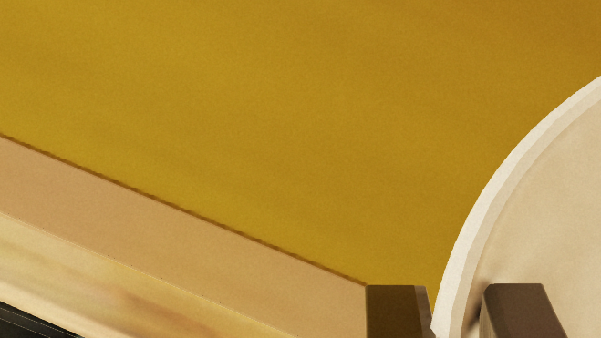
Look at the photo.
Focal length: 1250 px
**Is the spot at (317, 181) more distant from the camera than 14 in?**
no

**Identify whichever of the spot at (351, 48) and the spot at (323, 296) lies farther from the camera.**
the spot at (351, 48)

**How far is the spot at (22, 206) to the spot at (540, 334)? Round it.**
6 in

